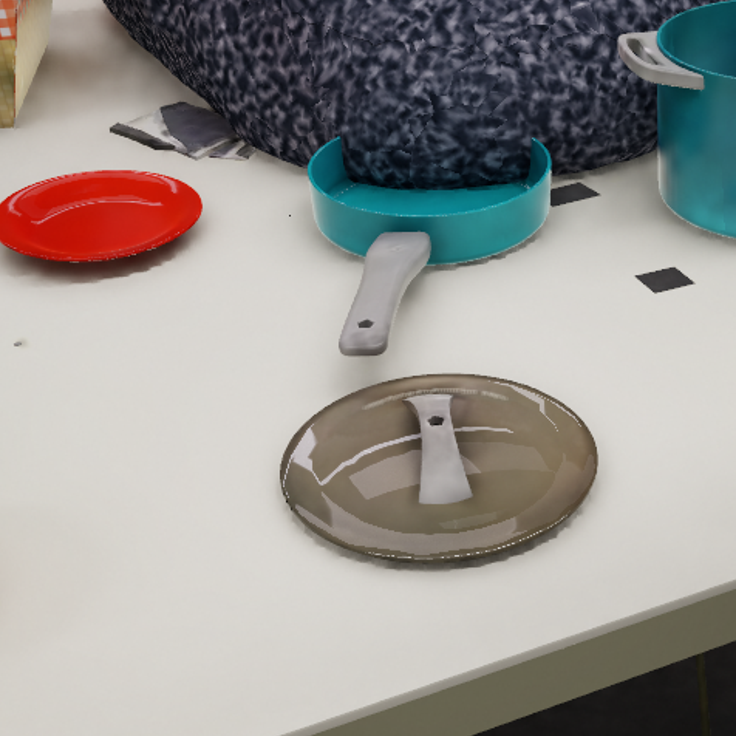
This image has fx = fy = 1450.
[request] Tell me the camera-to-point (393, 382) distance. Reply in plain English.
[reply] The range from the camera to point (393, 382) is 56.0cm.
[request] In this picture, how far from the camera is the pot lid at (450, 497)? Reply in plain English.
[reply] The estimated depth of the pot lid at (450, 497) from the camera is 48.7cm.
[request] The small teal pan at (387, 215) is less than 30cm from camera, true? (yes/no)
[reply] no
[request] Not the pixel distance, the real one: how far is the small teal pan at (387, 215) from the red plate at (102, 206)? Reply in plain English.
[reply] The distance separating the small teal pan at (387, 215) and the red plate at (102, 206) is roughly 15.7cm.
